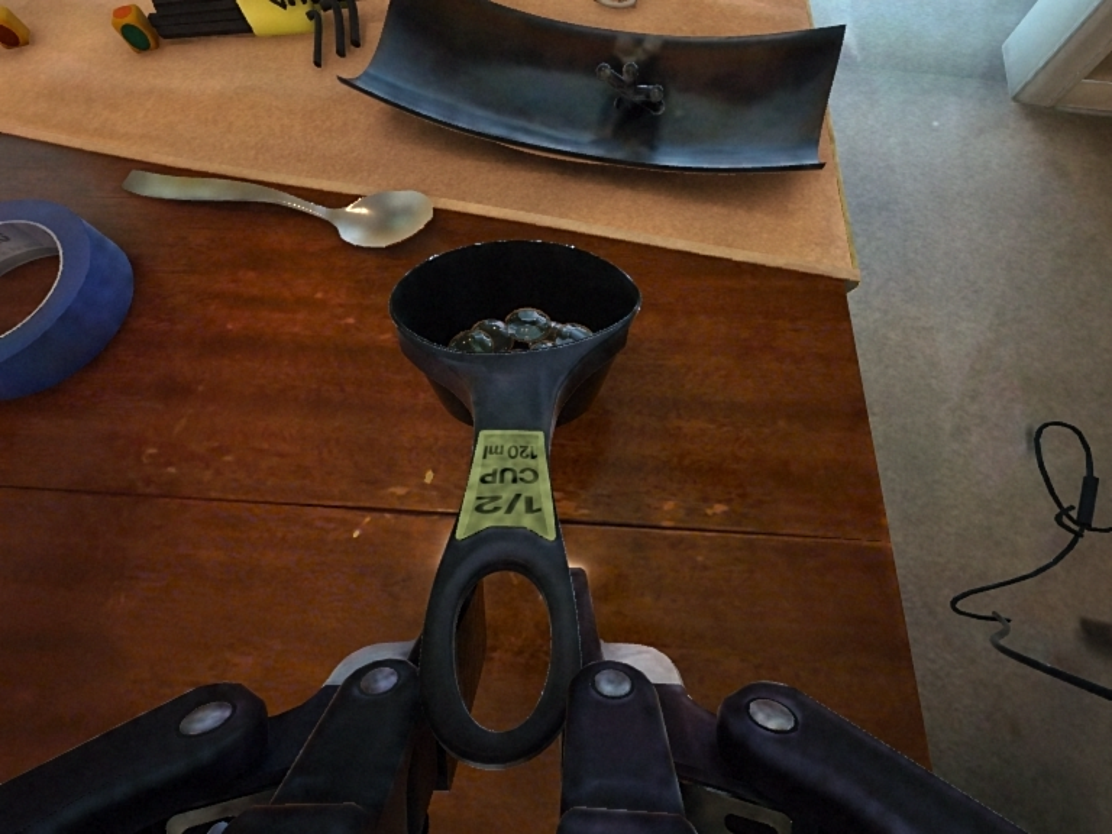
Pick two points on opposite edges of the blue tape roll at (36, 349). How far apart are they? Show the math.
Actual span ~ 9.2 cm
Edges: (66, 208), (66, 377)
Apparent span = 377 - 208 = 169 px
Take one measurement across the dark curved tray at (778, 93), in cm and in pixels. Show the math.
Actual span ~ 26.0 cm
Edges: (363, 71), (828, 103)
Apparent span = sqrt((828 - 363)**2 + (103 - 71)**2) = 466 px
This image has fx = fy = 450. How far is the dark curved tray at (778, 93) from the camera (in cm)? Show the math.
Distance = focal length * actual span / apparent span = 450 * 26.0 / 466 = 25.1 cm
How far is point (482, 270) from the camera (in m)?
0.183
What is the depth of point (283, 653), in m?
0.187
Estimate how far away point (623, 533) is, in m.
0.197
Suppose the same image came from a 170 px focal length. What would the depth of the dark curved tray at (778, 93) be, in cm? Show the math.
Distance = focal length * actual span / apparent span = 170 * 26.0 / 466 = 9.5 cm
